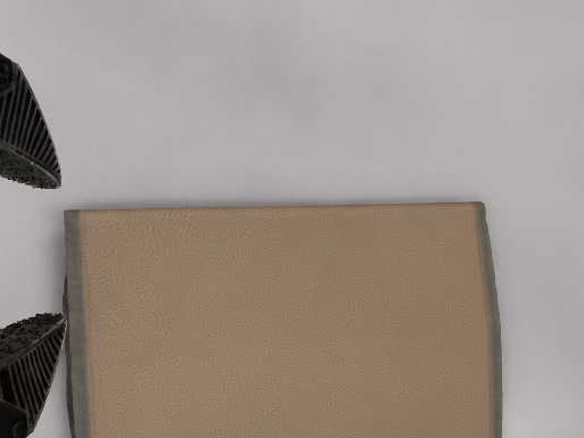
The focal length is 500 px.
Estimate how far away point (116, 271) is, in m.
0.341
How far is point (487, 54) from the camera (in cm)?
45.7
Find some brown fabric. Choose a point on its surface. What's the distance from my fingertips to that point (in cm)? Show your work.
Where the fingertips would meet: at (54, 250), depth ~ 20.1 cm
Brown fabric: at (187, 327), depth ~ 34.8 cm
Ahead = object depth - fingertip depth = 34.8 - 20.1 = 14.7 cm
Right of the fingertips ~ 4.1 cm
Down from the fingertips ~ 4.9 cm
Straight-line distance = sqrt(ahead**2 + right**2 + down**2) = sqrt(14.7**2 + 4.1**2 + 4.9**2) = 16.0 cm
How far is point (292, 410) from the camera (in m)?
0.368
